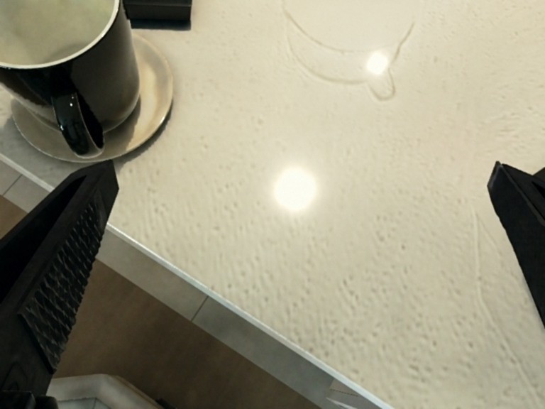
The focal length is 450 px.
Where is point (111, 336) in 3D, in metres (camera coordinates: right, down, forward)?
(-0.384, 0.316, 1.078)

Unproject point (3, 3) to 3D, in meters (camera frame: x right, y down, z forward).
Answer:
(-0.163, -0.122, 0.274)

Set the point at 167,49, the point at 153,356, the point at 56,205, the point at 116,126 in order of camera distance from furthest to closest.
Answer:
the point at 153,356, the point at 167,49, the point at 116,126, the point at 56,205

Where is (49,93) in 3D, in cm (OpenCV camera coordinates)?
(-12.3, -6.1, 24.9)

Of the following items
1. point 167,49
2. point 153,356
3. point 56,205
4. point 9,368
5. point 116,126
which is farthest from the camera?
point 153,356

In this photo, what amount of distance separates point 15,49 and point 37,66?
8.5 centimetres

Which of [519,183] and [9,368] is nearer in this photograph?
[9,368]

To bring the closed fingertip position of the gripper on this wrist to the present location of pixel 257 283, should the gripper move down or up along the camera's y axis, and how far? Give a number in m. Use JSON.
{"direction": "down", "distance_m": 0.059}

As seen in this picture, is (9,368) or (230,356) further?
(230,356)

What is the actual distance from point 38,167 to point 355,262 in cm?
23.0

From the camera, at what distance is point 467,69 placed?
365 millimetres

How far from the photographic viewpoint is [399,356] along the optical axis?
28.6 centimetres

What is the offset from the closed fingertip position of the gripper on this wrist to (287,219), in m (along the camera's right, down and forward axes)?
(0.004, 0.017, 0.193)

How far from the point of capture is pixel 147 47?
34.6 cm

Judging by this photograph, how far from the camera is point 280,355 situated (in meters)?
1.08

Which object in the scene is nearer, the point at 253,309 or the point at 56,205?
the point at 56,205

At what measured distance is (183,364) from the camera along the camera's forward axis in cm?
106.5

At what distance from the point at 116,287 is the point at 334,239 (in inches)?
36.69

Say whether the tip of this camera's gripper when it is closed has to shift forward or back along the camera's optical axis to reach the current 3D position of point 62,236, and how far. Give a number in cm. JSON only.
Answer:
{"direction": "back", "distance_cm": 2.9}

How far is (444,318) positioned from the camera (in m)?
0.30

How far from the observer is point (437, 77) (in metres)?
0.36

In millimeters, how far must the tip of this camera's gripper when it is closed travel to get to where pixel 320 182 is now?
207

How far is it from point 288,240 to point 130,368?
35.34 inches

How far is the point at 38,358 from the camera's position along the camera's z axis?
0.276 feet

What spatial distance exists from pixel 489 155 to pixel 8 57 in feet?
1.12

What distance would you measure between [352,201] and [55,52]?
237 millimetres

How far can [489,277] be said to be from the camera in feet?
1.01
